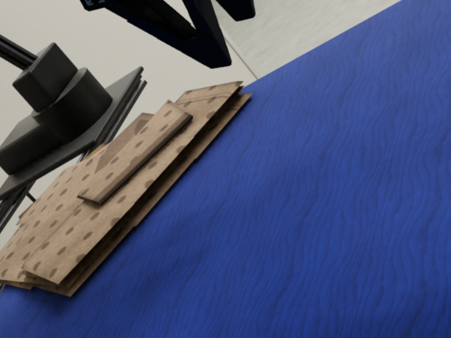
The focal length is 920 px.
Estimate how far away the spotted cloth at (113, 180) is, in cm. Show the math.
Actual size ≈ 21.6 cm
Edge pixels: (16, 286), (201, 87)
Apparent size = √((201 − 16)² + (286 − 87)²) = 272 px
Distance from the camera = focal length × actual size / apparent size = 920 × 21.6 / 272 = 73.1 cm
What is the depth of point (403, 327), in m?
0.368
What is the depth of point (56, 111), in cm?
125.2
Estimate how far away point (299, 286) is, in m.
0.445
